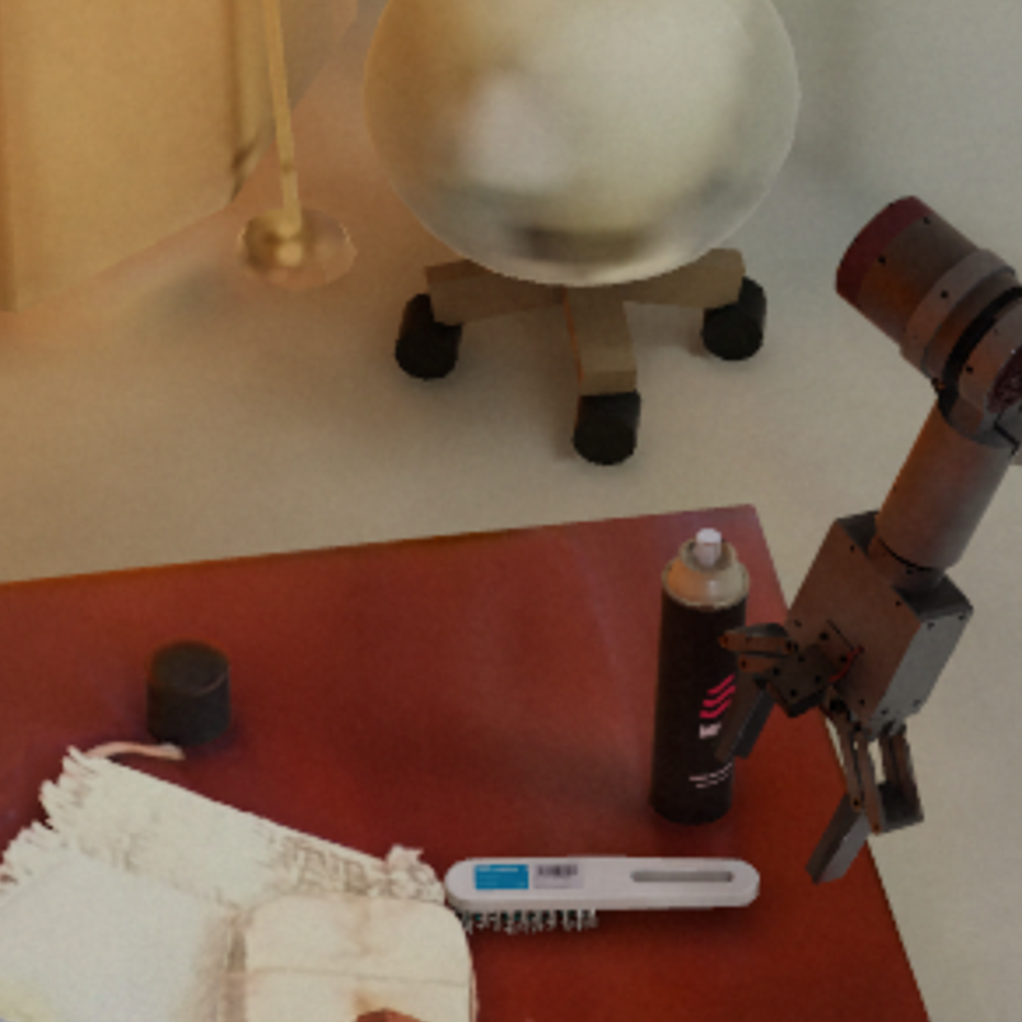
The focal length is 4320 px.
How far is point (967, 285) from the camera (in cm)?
219.8
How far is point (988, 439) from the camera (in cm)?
223.0
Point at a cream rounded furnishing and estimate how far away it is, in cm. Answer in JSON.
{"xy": [523, 64], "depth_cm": 377.3}
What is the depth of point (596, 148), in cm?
378.5
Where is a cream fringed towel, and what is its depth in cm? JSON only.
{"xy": [148, 943], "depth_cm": 241.5}
